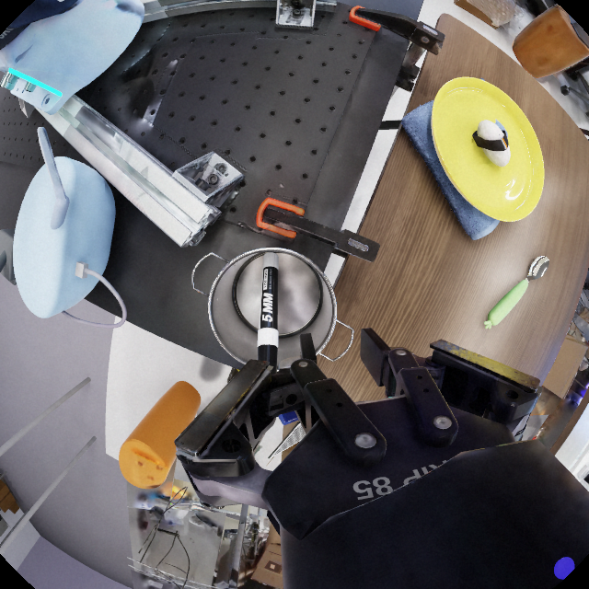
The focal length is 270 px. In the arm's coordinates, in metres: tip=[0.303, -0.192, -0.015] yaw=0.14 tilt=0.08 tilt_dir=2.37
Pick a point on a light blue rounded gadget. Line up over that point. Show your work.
Light blue rounded gadget: pixel (72, 205)
Where the gripper would land: (329, 327)
Gap right in the image ≈ -0.195 m
Gap up in the image ≈ 0.115 m
Image right, in the arm's axes = (cos(yaw), sin(yaw)) = (cos(0.14), sin(0.14)) = (0.990, 0.140)
Image up, in the arm's axes = (-sin(yaw), cos(yaw)) = (-0.140, 0.990)
Move = gap right · image right + gap up · image up = -0.195 · (0.990, 0.140) + 0.115 · (-0.140, 0.990) = (-0.209, 0.087) m
Goal = tip + move = (0.303, -0.192) + (-0.209, 0.087) = (0.094, -0.105) m
Length of the move = √((-0.209)² + 0.087²) = 0.226 m
Already lined up (within 0.02 m)? 0.226 ≥ 0.02, so no
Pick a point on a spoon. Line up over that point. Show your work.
Spoon: pixel (537, 267)
Where the gripper would land: (329, 327)
Gap right in the image ≈ 0.329 m
Gap up in the image ≈ 0.025 m
Image right, in the arm's axes = (cos(yaw), sin(yaw)) = (cos(0.14), sin(0.14)) = (0.990, 0.140)
Image up, in the arm's axes = (-sin(yaw), cos(yaw)) = (-0.140, 0.990)
Move = gap right · image right + gap up · image up = 0.329 · (0.990, 0.140) + 0.025 · (-0.140, 0.990) = (0.322, 0.071) m
Goal = tip + move = (0.303, -0.192) + (0.322, 0.071) = (0.625, -0.121) m
Length of the move = √(0.322² + 0.071²) = 0.330 m
Already lined up (within 0.02 m)? 0.330 ≥ 0.02, so no
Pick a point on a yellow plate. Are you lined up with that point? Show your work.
Yellow plate: pixel (513, 196)
Where the gripper would land: (329, 327)
Gap right in the image ≈ 0.256 m
Gap up in the image ≈ 0.118 m
Image right, in the arm's axes = (cos(yaw), sin(yaw)) = (cos(0.14), sin(0.14)) = (0.990, 0.140)
Image up, in the arm's axes = (-sin(yaw), cos(yaw)) = (-0.140, 0.990)
Move = gap right · image right + gap up · image up = 0.256 · (0.990, 0.140) + 0.118 · (-0.140, 0.990) = (0.237, 0.153) m
Goal = tip + move = (0.303, -0.192) + (0.237, 0.153) = (0.540, -0.039) m
Length of the move = √(0.237² + 0.153²) = 0.282 m
Lined up (within 0.02 m)? 0.282 ≥ 0.02, so no
